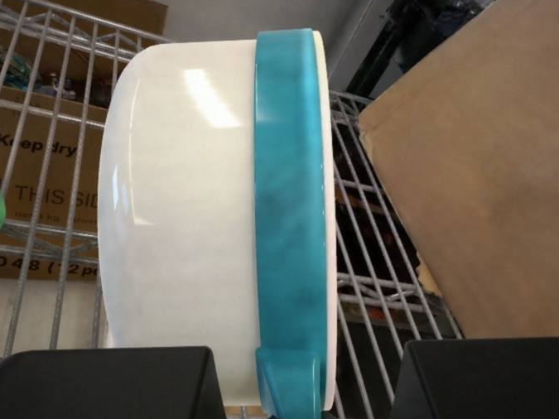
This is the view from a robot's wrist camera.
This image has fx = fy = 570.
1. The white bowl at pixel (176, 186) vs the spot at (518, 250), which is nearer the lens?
the white bowl at pixel (176, 186)
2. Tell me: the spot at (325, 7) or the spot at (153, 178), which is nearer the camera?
the spot at (153, 178)
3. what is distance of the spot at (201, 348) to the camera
0.050 metres
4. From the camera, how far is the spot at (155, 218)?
0.138 metres
